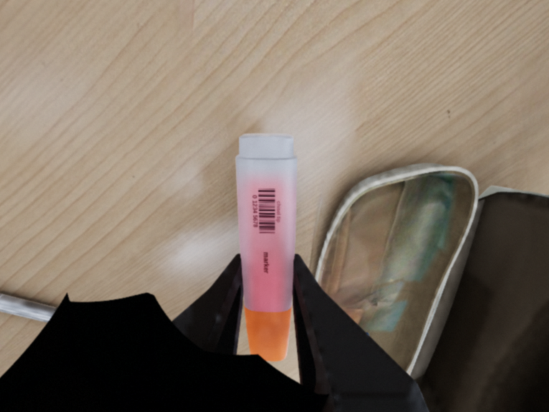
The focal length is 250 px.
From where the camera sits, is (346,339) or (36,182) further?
(36,182)

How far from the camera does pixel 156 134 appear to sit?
0.514 feet

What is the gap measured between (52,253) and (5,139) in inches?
3.03

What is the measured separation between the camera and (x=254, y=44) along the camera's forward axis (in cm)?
14.6

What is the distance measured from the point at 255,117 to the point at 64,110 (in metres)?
0.11

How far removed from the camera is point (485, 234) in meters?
0.19

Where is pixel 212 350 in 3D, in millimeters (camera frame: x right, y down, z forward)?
(-18, 42, 72)

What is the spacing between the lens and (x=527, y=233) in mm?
161

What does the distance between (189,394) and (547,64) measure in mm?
276

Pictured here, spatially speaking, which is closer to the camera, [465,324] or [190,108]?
[190,108]

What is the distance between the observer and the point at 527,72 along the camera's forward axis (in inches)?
6.88

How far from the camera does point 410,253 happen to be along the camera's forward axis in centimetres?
20.5

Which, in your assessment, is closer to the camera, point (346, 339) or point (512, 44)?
point (346, 339)

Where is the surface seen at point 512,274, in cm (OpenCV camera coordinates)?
(16.2, 4.7, 17.0)

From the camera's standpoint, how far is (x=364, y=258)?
20.4 centimetres

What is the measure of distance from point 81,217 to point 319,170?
0.545 ft

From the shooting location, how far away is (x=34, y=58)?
0.14 m
